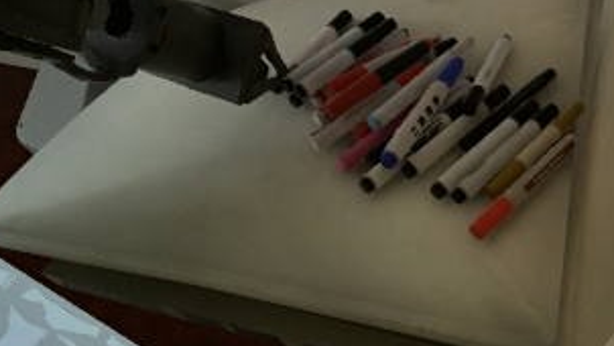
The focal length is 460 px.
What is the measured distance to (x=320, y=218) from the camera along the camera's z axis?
38.8 cm

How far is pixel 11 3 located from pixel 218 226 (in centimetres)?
19.2

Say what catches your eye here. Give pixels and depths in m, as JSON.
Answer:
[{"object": "blue capped marker", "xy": [432, 102], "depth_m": 0.400}, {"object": "gold marker", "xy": [525, 155], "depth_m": 0.361}, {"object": "black capped white marker", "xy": [332, 49], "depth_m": 0.483}]

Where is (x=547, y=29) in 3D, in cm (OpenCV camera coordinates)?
(27.1, -16.3, 47.9)

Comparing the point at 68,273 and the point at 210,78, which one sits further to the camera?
the point at 68,273

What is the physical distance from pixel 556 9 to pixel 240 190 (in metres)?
0.41

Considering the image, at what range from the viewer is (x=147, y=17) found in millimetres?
341

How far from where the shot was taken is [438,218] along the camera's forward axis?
359 millimetres

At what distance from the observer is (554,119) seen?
385mm

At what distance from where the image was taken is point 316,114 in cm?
44.8

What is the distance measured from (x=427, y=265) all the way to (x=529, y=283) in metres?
0.08

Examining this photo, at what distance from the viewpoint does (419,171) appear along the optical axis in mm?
384

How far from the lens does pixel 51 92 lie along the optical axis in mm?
1372

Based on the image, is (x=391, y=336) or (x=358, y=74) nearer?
(x=391, y=336)

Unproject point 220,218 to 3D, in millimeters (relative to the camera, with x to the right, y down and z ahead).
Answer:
(-63, 39, 412)

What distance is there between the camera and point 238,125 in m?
0.48

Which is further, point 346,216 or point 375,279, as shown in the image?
point 346,216

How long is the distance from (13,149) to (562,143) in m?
2.01
